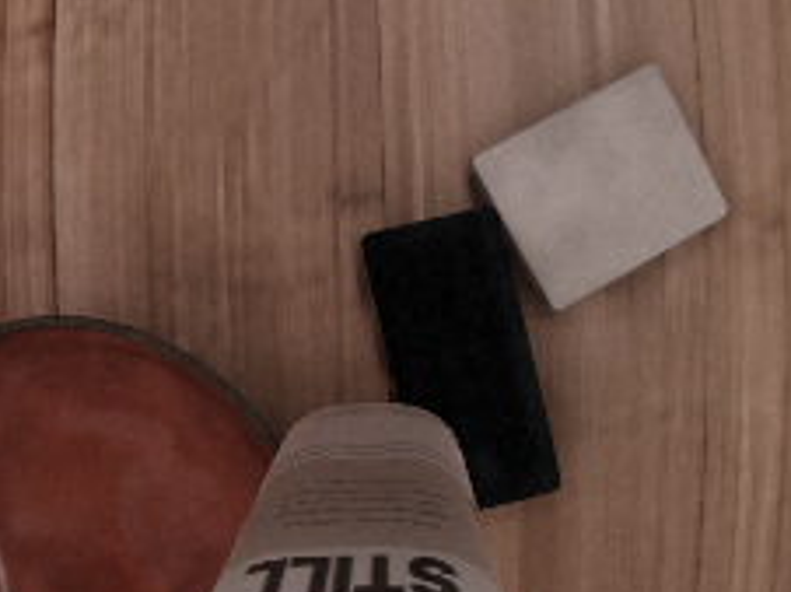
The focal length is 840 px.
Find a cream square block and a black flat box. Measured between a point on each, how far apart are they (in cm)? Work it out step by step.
Cream square block: pixel (582, 204), depth ≈ 35.8 cm
Black flat box: pixel (428, 296), depth ≈ 35.1 cm
Gap across the image ≈ 7.7 cm
Depth gap = 35.8 − 35.1 = 0.7 cm
Distance = √(gap across the image² + depth gap²) = √(7.7² + 0.7²) = 7.7 cm
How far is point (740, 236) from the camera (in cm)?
37.8
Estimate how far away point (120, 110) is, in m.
0.38
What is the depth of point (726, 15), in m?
0.38
